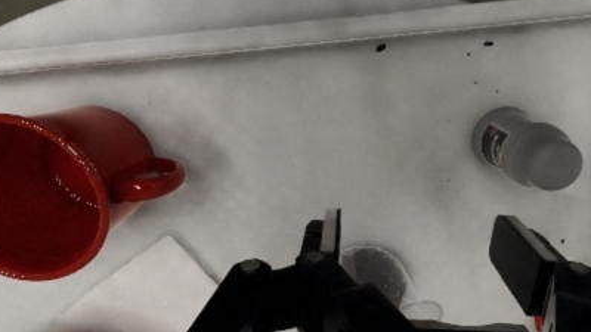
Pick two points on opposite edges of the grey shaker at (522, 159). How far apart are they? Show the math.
Real size ≈ 3.6 cm
Endpoints: (512, 181), (541, 122)
Size in the image = sqrt((541 - 512)^2 + (181 - 122)^2) = 66 px
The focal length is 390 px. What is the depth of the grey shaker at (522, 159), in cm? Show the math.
Depth = focal length * real size / size in the image = 390 * 3.6 / 66 = 21.3 cm
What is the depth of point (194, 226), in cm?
29.3
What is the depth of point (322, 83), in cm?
25.9
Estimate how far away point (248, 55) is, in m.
0.251
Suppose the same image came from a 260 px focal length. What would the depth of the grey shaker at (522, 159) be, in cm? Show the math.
Depth = focal length * real size / size in the image = 260 * 3.6 / 66 = 14.2 cm
